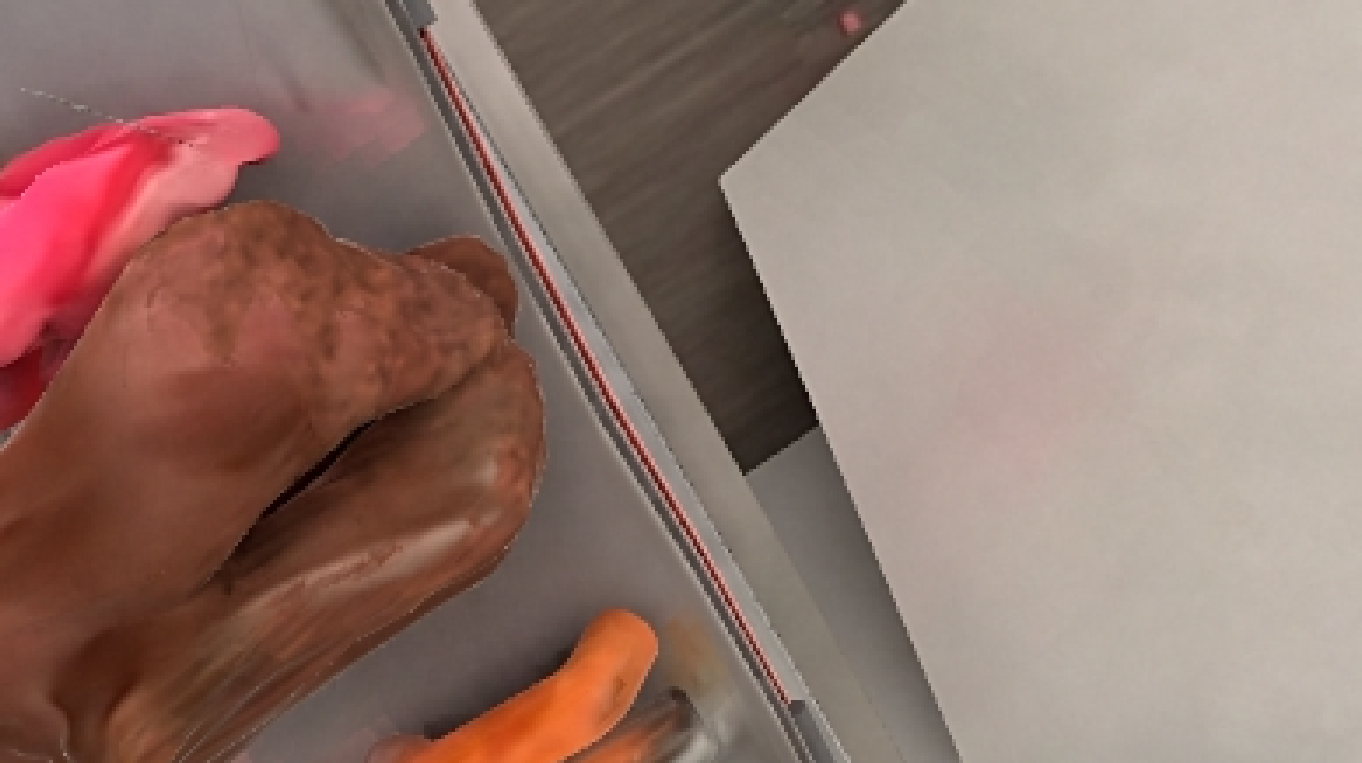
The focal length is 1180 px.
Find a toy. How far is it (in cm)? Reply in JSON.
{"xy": [204, 526], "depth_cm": 13.9}
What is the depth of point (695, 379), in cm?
107.2
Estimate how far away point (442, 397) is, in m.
0.164
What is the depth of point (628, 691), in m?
0.201
